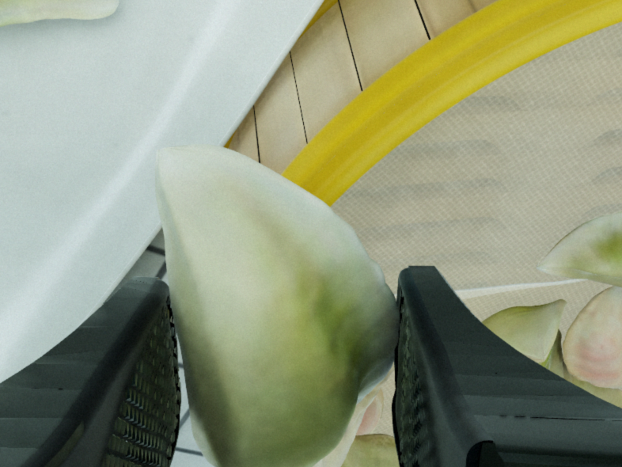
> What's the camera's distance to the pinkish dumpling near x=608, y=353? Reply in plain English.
Approximately 0.281 meters.
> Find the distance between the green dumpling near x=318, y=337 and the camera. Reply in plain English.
0.121 meters, roughly.
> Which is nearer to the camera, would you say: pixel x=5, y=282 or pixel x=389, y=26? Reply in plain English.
pixel x=389, y=26
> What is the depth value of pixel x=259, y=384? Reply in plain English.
Maybe 0.113 meters.
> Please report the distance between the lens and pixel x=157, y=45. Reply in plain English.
The depth is 0.236 meters.
